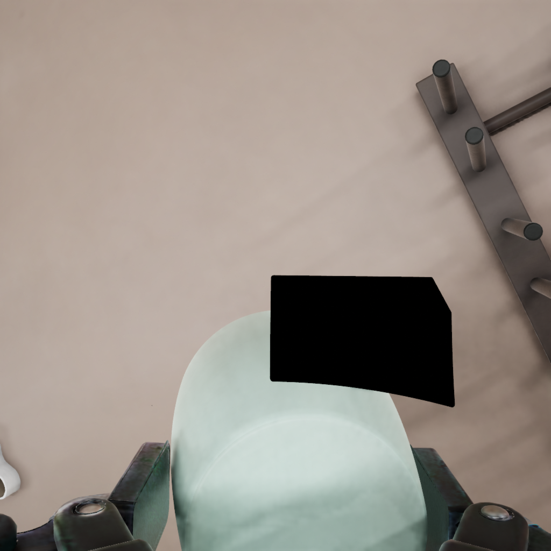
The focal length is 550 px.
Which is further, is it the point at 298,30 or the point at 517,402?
the point at 298,30

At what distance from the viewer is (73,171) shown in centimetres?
45.5

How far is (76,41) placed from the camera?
44.3 centimetres

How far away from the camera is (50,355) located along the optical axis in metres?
0.481

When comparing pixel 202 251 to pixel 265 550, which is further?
pixel 202 251

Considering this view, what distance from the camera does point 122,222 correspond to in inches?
17.45

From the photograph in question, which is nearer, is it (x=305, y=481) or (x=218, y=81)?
(x=305, y=481)

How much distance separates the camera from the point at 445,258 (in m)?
0.360

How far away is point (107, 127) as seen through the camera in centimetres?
44.0

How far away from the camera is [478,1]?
1.116 ft

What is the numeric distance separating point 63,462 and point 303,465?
43.3 centimetres

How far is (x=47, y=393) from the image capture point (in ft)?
1.593

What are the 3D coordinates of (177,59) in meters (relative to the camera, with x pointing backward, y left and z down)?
(-0.414, 0.073, -0.162)

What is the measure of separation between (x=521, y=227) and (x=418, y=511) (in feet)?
0.561

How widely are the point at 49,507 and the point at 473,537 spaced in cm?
49.0

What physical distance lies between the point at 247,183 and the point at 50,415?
10.74 inches

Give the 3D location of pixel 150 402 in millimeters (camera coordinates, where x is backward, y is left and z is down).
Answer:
(-449, 102, 103)
